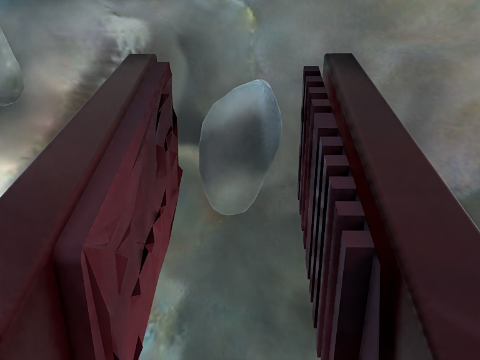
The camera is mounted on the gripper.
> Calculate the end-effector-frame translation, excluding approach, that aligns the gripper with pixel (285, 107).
Right: 7 millimetres, up: 0 millimetres.
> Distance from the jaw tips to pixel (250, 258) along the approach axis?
6 millimetres.
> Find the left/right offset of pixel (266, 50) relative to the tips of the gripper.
Right: 4 millimetres.
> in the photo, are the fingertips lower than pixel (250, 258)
No.
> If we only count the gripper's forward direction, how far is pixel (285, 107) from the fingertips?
8 millimetres.
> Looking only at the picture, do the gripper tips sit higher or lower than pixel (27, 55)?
Lower.
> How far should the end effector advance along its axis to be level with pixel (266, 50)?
8 millimetres.
